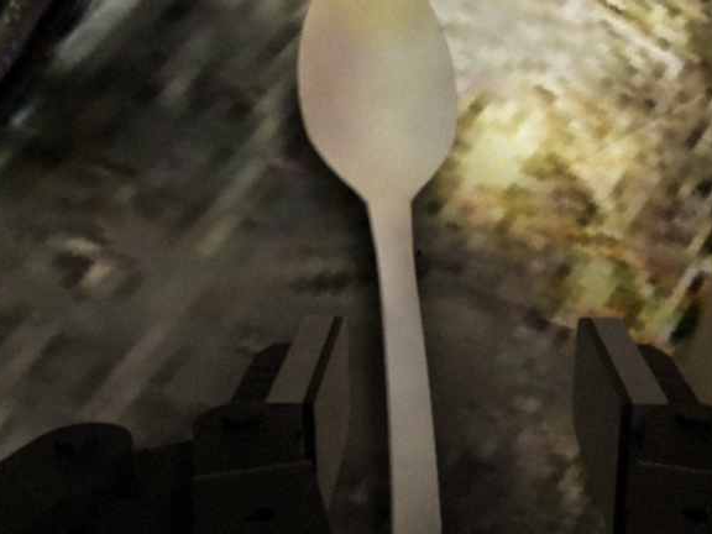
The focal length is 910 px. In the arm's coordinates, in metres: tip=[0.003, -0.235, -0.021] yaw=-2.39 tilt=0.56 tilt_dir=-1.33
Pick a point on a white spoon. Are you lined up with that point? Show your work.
White spoon: pixel (387, 52)
Going straight down, the gripper lands at: (428, 385)
Error right in the picture ≈ -0.009 m
Error up in the picture ≈ 0.068 m
Picture right, in the arm's axes = (cos(yaw), sin(yaw)) = (cos(-2.39), sin(-2.39)) = (-0.731, -0.683)
Picture up, in the arm's axes = (-sin(yaw), cos(yaw)) = (0.683, -0.731)
Move = error right × picture right + error up × picture up = -0.009 × (-0.731, -0.683) + 0.068 × (0.683, -0.731) = (0.053, -0.044) m
New position = tip + move = (0.003, -0.235) + (0.053, -0.044) = (0.056, -0.279) m
Length of the move = √(0.053² + (-0.044)²) = 0.069 m
Lined up (within 0.02 m)? 0.069 ≥ 0.02, so no
